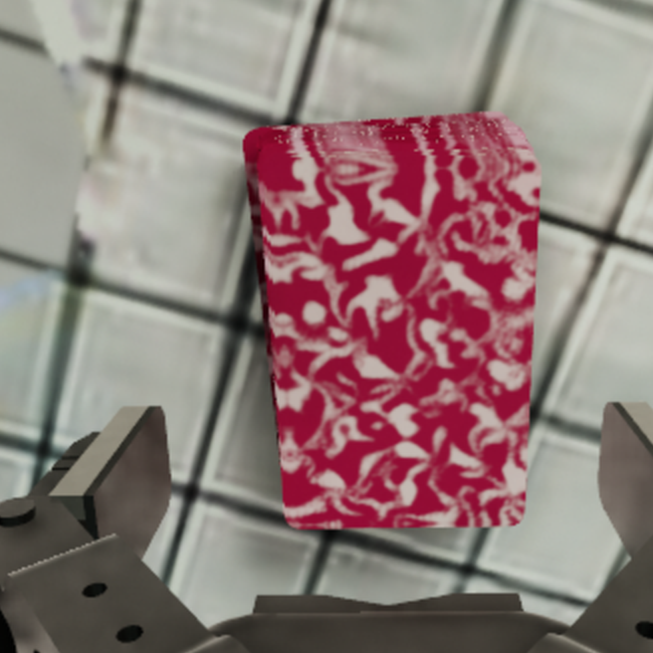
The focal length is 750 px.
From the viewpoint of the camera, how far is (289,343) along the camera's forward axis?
169 mm

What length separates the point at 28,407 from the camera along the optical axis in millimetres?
196

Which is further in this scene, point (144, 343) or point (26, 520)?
point (144, 343)

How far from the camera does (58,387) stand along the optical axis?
0.19 metres

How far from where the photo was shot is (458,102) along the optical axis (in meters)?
0.17

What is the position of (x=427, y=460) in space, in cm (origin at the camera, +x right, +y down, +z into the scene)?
(2.4, 3.1, 17.5)

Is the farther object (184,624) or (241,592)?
(241,592)

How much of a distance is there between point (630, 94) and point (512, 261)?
47 millimetres

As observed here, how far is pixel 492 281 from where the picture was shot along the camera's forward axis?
162 mm

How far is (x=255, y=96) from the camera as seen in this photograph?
0.17m

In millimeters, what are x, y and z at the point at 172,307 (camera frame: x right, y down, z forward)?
(-37, -5, 186)

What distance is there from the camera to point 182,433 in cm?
19.5

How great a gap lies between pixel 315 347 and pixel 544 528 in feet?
0.27

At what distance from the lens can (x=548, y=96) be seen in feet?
0.54

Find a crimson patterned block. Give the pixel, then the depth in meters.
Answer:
[387, 217], 0.159 meters

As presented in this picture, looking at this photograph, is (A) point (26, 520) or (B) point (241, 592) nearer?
(A) point (26, 520)

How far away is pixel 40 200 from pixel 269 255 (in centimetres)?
5.8

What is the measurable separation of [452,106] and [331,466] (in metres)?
0.09
